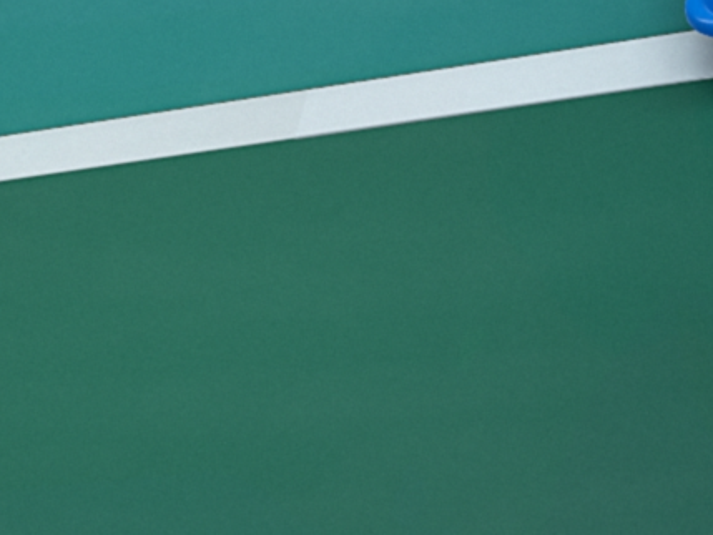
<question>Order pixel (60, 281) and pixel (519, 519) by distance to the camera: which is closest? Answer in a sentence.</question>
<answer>The nearer one is pixel (519, 519).</answer>
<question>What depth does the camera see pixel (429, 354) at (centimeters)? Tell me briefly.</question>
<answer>Depth: 102.9 cm.</answer>
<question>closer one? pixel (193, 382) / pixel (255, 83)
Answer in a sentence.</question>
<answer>It's pixel (193, 382).</answer>
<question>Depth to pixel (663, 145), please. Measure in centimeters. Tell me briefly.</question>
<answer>110.1 cm, roughly.</answer>
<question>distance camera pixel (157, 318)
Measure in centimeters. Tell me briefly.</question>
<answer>About 110.2 cm.</answer>
